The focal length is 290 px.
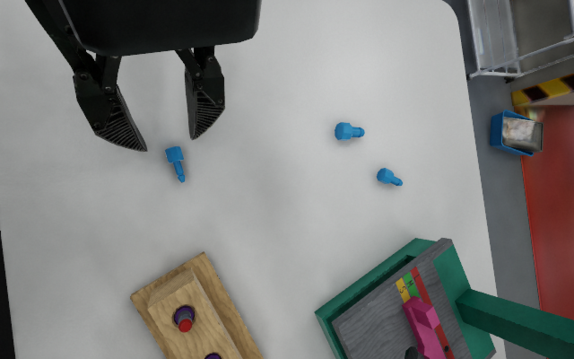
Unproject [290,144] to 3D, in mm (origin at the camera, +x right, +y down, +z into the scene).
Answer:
(4, -42, 348)

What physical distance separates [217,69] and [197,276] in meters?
0.198

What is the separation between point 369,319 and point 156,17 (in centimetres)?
32.1

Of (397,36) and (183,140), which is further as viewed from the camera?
(397,36)

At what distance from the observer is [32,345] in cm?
24.8

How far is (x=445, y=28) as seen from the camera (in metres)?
0.459

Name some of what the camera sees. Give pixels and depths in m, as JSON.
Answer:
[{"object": "bit block", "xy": [179, 287], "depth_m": 0.241}, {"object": "stop", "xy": [422, 320], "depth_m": 0.303}, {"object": "blue bin", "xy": [496, 142], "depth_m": 1.640}, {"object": "rack", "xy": [487, 30], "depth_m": 1.615}, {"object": "large rivet", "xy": [346, 128], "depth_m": 0.354}, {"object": "small rivet", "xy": [173, 154], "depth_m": 0.284}]

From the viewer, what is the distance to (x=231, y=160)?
32.1 cm

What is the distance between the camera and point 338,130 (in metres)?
0.362

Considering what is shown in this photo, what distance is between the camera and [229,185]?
31.8 centimetres

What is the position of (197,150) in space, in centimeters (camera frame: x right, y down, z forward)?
(-9.5, -3.1, 30.8)

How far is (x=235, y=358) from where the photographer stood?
0.822ft

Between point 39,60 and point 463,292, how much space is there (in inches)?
20.22

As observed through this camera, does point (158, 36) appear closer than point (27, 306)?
Yes

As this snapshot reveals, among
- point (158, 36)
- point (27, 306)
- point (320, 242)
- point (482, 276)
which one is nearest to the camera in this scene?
point (158, 36)

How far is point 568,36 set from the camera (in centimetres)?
124.4

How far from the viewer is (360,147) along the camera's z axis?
386 mm

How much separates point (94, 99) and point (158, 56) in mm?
128
